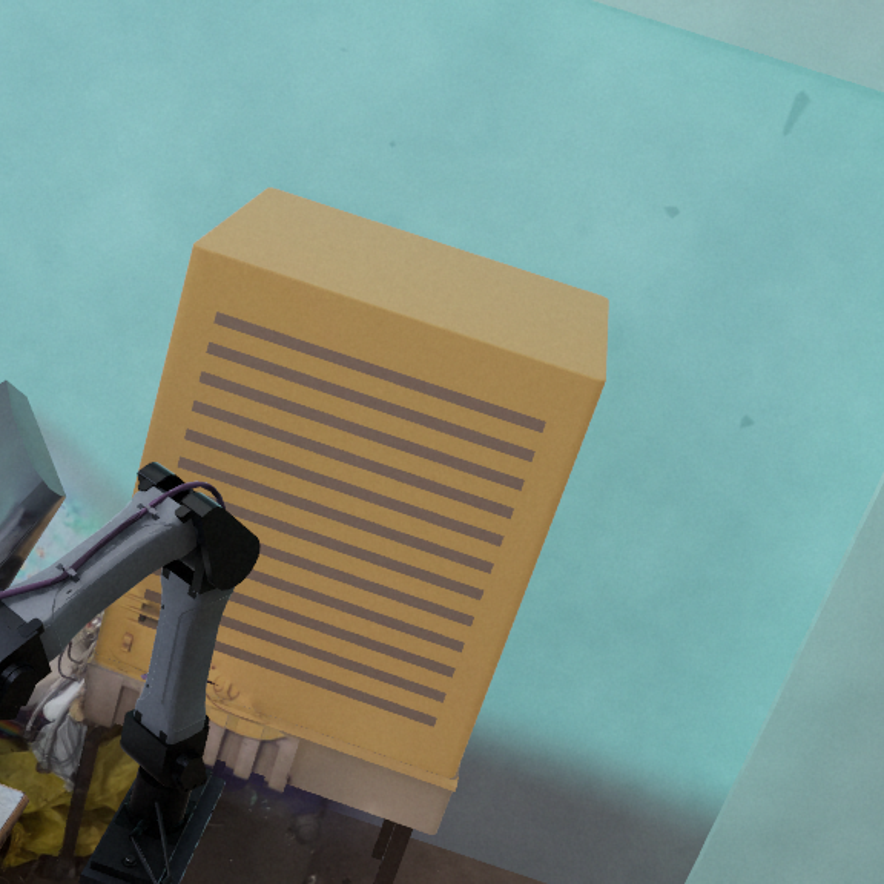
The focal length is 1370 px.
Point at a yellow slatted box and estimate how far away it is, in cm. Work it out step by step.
Pixel: (373, 505)
Edge pixels: (245, 781), (424, 237)
Size in the image = √((424 - 245)² + (781 - 237)²) = 573 px
True size ≈ 94.1 cm
Distance from the camera = focal length · true size / size in the image = 1370 · 94.1 / 573 = 225.0 cm
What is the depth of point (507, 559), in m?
2.054
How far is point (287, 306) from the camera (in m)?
1.975
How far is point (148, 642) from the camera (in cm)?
221.7
